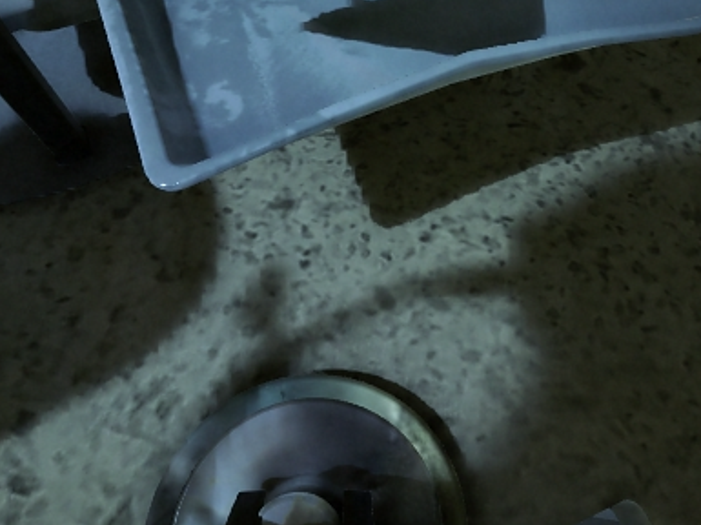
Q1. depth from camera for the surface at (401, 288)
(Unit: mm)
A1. Roughly 152 mm.

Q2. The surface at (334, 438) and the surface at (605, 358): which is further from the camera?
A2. The more distant is the surface at (605, 358).

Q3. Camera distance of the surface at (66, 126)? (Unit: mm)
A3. Maybe 154 mm.

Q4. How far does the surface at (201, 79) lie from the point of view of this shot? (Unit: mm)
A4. Close to 104 mm.

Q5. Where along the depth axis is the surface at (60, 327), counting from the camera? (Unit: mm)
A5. Roughly 144 mm.

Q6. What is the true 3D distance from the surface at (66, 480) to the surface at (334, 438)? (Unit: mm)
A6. About 77 mm.

